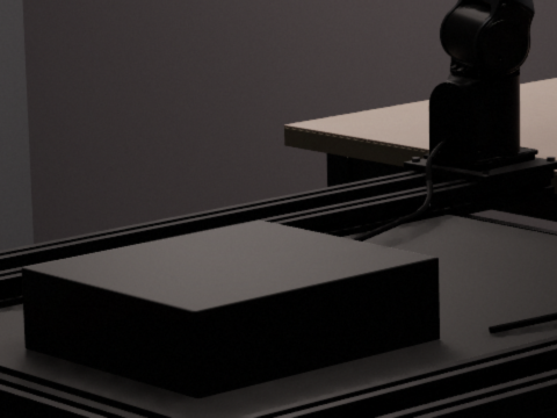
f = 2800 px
Prompt: How far off is the long thin rod at column 551, row 317 from whoever took this picture in metres? Return JSON.
Response: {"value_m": 2.3}

Prompt: What depth would a depth sensor at the camera report for the surface at column 166, row 365 in metres? Return JSON.
Response: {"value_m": 2.2}

Prompt: Figure out whether the surface at column 458, row 164 or the surface at column 554, row 361 is nearer the camera. Return JSON.
Response: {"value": "surface at column 554, row 361"}

Prompt: Work out how far the surface at column 56, row 281 is from the camera's viewpoint. Give it in metres. Return JSON.
Response: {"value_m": 2.3}

Prompt: how far away is the surface at column 267, row 217 from the camera in this shot
Give it in metres. Return JSON.
Response: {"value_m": 2.8}

